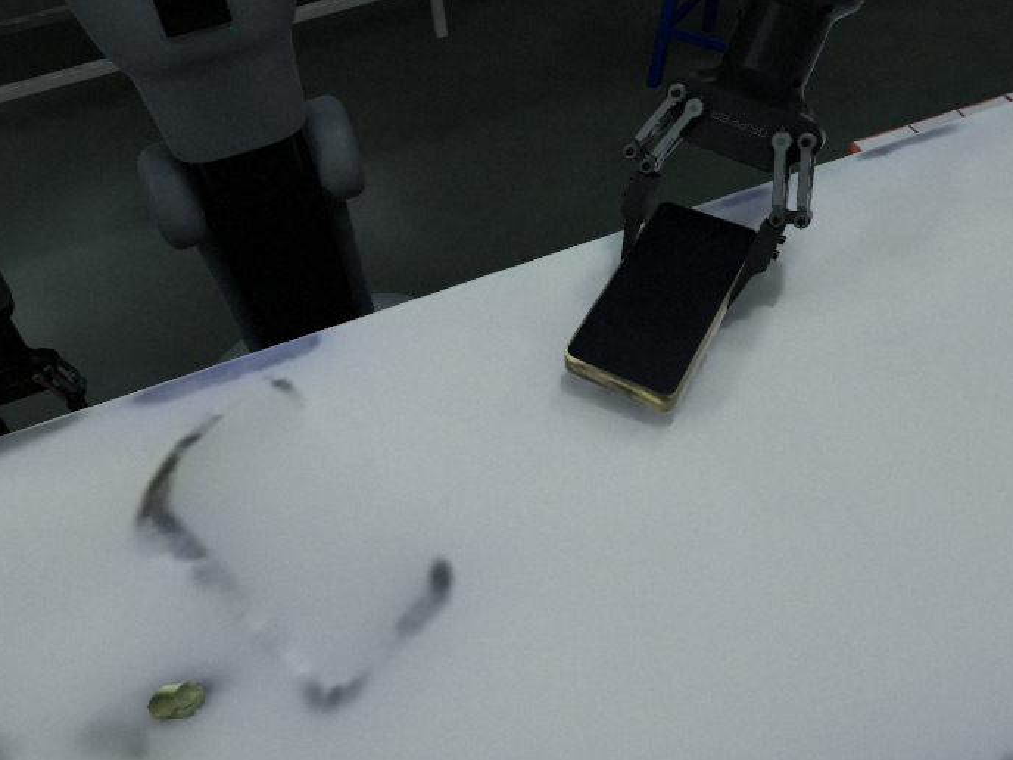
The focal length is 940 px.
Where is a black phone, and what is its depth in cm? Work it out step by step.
Position in the image: (658, 326)
Endpoints: (612, 275), (717, 330)
Size in the image = sqrt((717 - 612)^2 + (330 - 275)^2) = 119 px
True size ≈ 7.1 cm
Depth = focal length * true size / size in the image = 940 * 7.1 / 119 = 56.1 cm
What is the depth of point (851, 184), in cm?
66.4
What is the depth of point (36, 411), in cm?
215.8
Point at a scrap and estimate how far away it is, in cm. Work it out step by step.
Position in the image: (181, 698)
Endpoints: (147, 706), (204, 696)
Size in the image = sqrt((204 - 147)^2 + (706 - 696)^2) = 58 px
True size ≈ 2.7 cm
Depth = focal length * true size / size in the image = 940 * 2.7 / 58 = 43.8 cm
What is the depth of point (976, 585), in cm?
45.6
